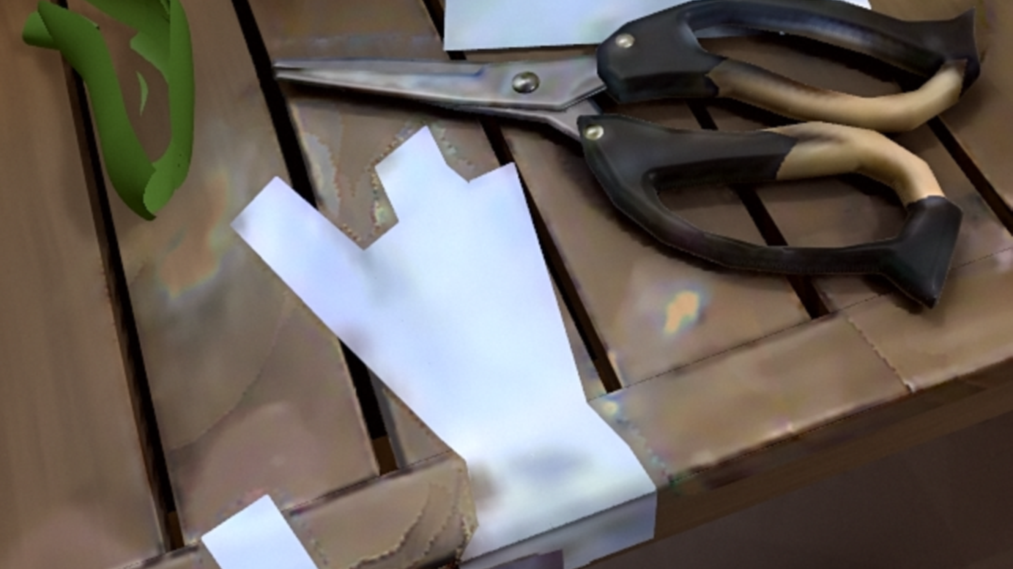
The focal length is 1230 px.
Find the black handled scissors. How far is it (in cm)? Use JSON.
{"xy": [563, 92], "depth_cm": 32.4}
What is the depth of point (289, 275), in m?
0.313
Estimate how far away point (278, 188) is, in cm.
32.9
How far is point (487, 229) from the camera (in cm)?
31.1
